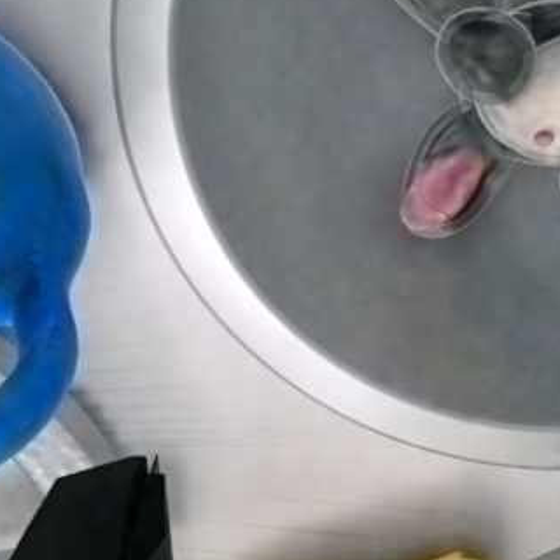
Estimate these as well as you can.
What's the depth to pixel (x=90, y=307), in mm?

278 millimeters

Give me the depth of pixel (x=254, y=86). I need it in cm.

29 centimeters

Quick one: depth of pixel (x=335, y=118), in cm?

30 centimeters

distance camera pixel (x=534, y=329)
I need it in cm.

30 centimeters

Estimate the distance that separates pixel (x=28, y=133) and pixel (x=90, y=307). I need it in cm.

5 centimeters

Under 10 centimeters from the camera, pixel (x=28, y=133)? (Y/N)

N

